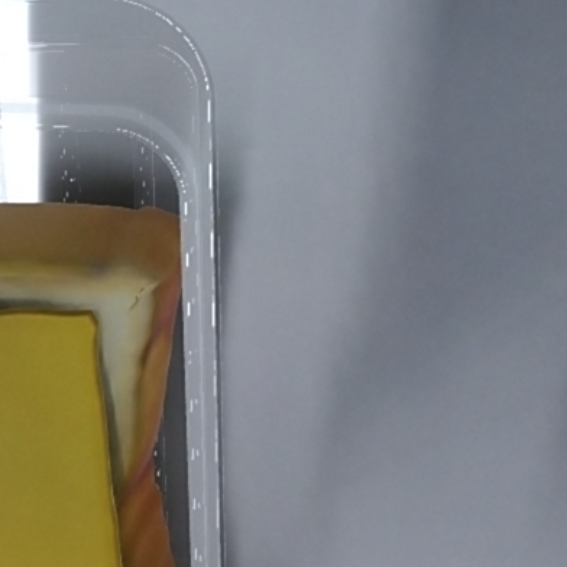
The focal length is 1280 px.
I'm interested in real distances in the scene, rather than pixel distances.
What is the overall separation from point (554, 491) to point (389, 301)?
1.61 inches

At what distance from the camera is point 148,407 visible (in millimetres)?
179

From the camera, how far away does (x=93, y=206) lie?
18.0 centimetres

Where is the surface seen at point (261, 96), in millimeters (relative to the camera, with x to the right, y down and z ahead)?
(-3, -27, 180)

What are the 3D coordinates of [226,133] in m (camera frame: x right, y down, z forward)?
(-0.008, -0.022, 0.183)

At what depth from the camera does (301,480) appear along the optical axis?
8.14 inches

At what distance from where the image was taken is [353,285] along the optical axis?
19.1 centimetres

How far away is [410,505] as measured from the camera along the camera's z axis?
0.207 m

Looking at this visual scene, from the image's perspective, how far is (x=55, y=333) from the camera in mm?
166

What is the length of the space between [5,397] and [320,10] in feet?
0.221

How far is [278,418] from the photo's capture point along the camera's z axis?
0.202m

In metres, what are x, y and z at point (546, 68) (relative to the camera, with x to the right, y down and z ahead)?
(0.036, -0.029, 0.175)

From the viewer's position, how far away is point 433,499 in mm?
206

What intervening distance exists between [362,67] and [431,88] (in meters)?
0.010

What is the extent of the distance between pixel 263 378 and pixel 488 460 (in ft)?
0.121

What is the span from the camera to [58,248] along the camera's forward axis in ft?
0.554
